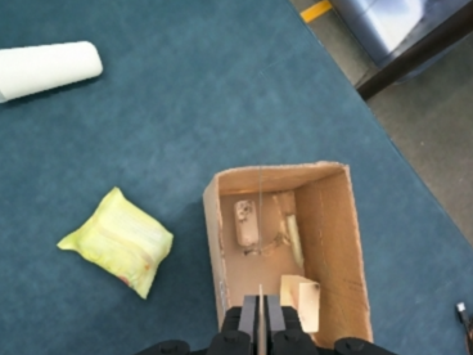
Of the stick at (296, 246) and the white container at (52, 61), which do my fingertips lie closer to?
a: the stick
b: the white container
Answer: a: the stick
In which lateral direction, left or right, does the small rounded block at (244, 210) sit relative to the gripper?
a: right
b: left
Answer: b: left
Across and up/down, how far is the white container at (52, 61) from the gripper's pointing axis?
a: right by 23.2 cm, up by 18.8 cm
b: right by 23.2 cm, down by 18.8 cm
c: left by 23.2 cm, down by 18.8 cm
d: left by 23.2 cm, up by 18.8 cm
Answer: d: left by 23.2 cm, up by 18.8 cm
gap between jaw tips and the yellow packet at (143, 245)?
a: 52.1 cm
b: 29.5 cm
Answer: b: 29.5 cm
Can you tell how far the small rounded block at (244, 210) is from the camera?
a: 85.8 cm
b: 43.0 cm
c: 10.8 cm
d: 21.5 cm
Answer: b: 43.0 cm
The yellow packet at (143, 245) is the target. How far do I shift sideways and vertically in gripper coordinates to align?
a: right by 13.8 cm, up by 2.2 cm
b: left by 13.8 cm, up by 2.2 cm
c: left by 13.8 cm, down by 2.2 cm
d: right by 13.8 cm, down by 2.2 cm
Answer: c: left by 13.8 cm, down by 2.2 cm
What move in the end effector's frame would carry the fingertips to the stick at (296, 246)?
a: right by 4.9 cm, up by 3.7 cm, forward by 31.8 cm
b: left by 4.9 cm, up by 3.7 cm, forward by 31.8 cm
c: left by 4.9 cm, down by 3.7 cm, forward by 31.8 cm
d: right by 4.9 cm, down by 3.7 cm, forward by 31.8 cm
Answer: d: right by 4.9 cm, down by 3.7 cm, forward by 31.8 cm
